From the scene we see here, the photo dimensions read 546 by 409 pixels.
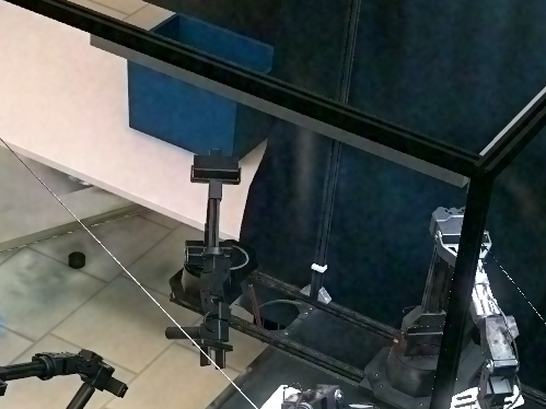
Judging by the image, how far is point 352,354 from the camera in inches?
134.27

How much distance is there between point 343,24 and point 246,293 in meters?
0.779

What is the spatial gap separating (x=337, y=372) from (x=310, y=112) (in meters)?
1.680

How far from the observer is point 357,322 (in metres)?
3.495

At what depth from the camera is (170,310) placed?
185.47 inches

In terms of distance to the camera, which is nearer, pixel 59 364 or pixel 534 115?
pixel 534 115

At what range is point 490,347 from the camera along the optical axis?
9.283 feet

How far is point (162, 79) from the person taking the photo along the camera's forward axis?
4.006 metres

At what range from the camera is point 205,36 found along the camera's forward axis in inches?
164.65

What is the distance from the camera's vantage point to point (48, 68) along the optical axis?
4.382m

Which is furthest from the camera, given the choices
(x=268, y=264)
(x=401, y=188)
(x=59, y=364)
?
(x=268, y=264)

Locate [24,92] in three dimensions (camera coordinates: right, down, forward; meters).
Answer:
(-0.660, -0.298, 4.267)

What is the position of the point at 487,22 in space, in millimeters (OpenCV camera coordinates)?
(408, -346, 3016)

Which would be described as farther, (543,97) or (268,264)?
(268,264)

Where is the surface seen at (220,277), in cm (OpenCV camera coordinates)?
(-10.6, 14.7, 322.3)

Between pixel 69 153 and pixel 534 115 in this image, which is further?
pixel 69 153

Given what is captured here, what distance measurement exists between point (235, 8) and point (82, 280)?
1.073 meters

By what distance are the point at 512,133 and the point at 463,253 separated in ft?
0.460

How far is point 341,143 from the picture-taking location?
3319 millimetres

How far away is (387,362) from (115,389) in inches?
23.38

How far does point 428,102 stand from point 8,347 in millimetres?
1821

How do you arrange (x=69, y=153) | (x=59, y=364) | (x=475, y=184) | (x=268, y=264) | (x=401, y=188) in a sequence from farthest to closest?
(x=69, y=153)
(x=268, y=264)
(x=401, y=188)
(x=59, y=364)
(x=475, y=184)

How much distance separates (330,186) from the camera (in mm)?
3355
